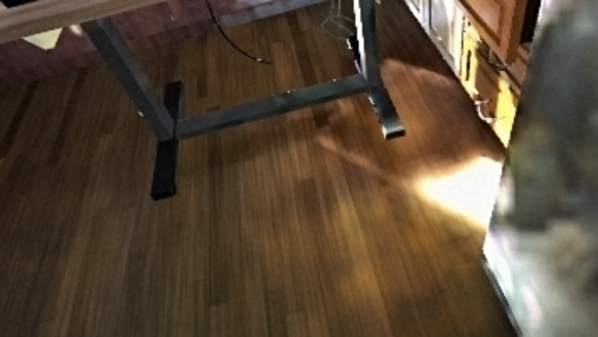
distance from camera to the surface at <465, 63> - 1.32 m
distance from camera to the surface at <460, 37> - 1.29 m
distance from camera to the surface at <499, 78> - 1.11 m
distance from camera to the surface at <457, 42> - 1.34 m
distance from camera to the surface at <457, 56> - 1.38 m
